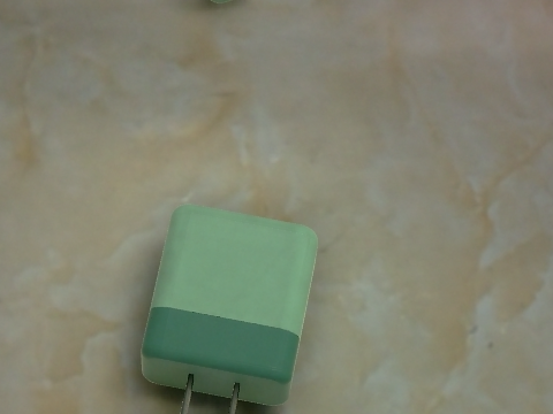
Query: How far is the spot at (172, 312) from where the picture was taken?
Result: The camera is 61.8 cm from the spot at (172, 312).
Query: Report the depth value at the spot at (437, 167).
Result: That's 66.8 cm.
Query: Please report the distance between the lens and the spot at (25, 89).
Result: Maybe 67.3 cm.
Query: Is the spot at (339, 398) more distant from the camera than 30 cm? Write 1 for yes and 0 for no.
Result: 1
Query: 100 cm: is the spot at (55, 377) farther than that from the camera? Write 1 for yes and 0 for no.
Result: 0
Query: Find the distance between the spot at (209, 378) and the camera.
Result: It's about 62.3 cm away.
Query: Camera-to-spot at (315, 93) range?
Result: Its depth is about 67.6 cm.
Query: How far from the spot at (172, 312) is the spot at (437, 167)?
Result: I get 9.8 cm.
